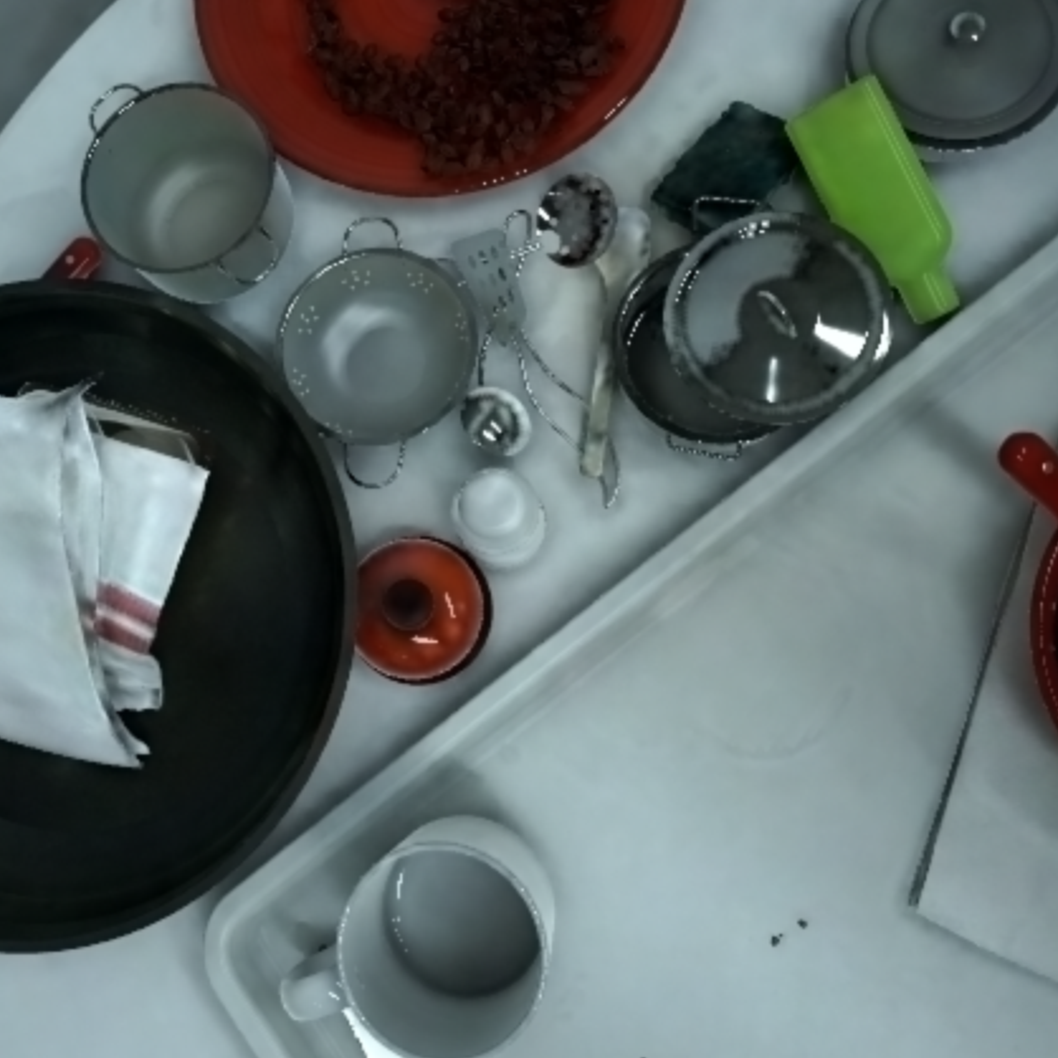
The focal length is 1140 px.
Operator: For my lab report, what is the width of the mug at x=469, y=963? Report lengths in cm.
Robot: Somewhere near 8.1 centimeters.
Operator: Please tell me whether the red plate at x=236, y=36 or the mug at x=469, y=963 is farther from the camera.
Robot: The red plate.
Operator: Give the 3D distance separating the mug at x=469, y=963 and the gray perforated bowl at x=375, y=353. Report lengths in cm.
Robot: ~29.1 centimeters
